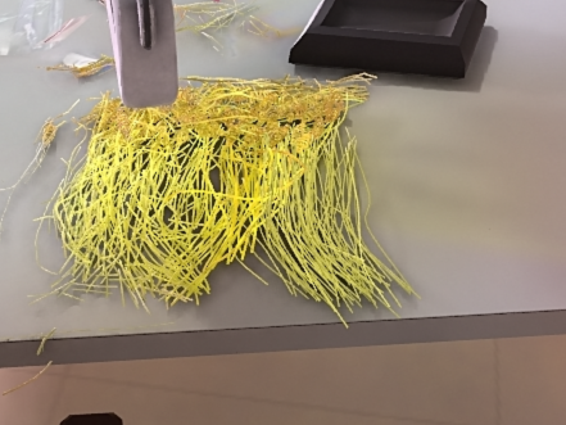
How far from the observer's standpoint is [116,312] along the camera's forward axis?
2.296 ft

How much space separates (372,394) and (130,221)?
89.3 cm

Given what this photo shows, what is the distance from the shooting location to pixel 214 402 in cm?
156.9

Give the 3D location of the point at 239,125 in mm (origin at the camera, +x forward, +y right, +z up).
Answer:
(835, -32, 65)

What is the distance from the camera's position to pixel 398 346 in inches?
65.21

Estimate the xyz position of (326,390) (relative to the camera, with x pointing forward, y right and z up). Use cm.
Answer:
(159.1, 6.1, -24.7)

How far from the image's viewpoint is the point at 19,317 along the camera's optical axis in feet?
2.277

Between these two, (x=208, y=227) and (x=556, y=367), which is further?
(x=556, y=367)

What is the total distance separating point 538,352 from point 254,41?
89.7 cm

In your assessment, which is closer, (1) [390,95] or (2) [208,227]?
(2) [208,227]

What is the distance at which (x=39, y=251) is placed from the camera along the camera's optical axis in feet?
2.418

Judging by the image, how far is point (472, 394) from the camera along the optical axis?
159.5 cm

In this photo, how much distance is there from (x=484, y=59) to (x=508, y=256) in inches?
9.03

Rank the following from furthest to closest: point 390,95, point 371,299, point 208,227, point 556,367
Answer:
point 556,367
point 390,95
point 208,227
point 371,299

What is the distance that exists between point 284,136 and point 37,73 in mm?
212

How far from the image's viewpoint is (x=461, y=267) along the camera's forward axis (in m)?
0.740

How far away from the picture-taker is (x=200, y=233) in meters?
0.752

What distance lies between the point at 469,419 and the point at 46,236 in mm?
951

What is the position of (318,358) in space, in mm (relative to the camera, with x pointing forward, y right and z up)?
(1633, 51, -208)

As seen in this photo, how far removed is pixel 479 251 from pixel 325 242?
0.338 ft

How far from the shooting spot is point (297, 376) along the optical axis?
160.7cm

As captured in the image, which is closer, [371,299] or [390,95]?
[371,299]

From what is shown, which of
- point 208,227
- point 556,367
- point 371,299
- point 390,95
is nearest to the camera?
point 371,299
